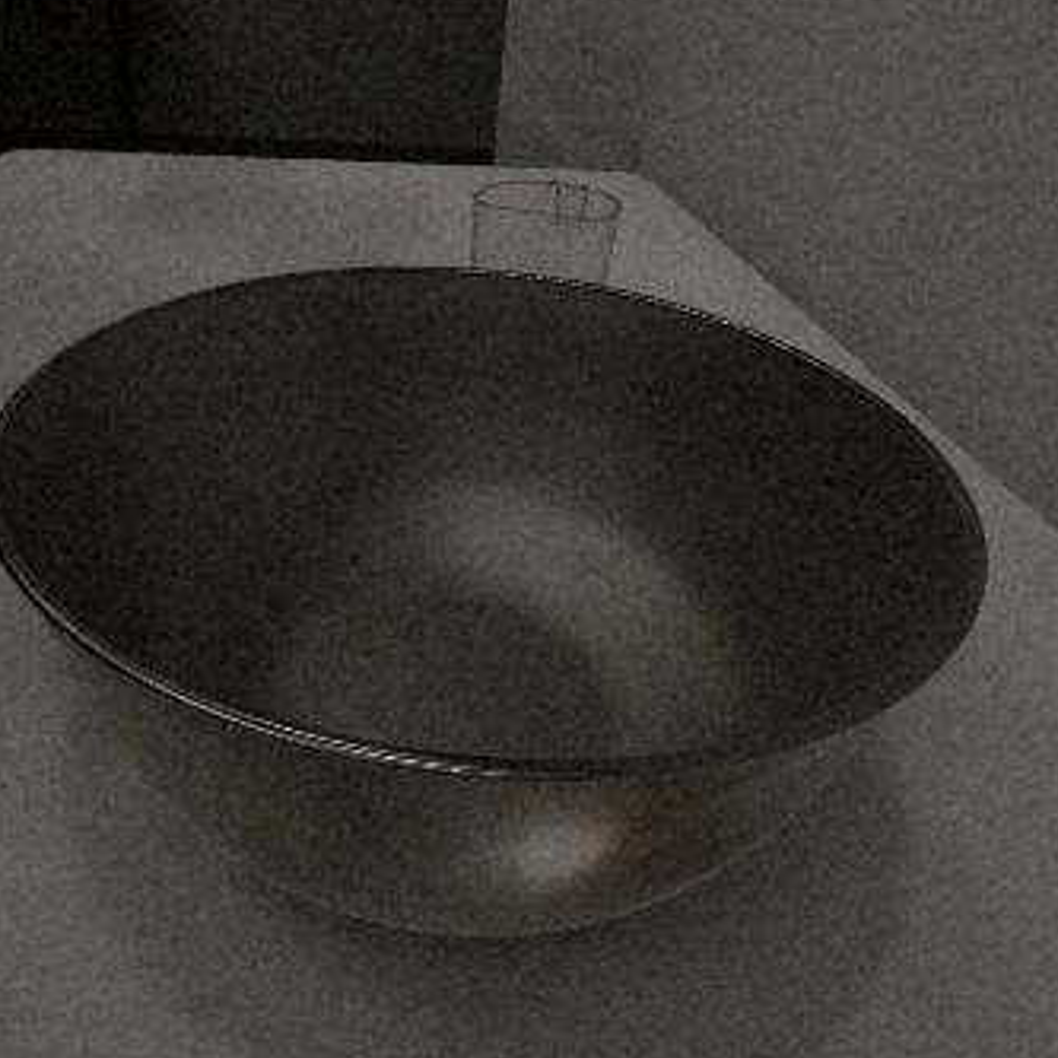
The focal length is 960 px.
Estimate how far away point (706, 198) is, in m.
0.734
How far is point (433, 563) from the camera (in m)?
0.320
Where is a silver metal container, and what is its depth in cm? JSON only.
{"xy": [516, 532], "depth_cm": 32.6}
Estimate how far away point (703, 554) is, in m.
0.292
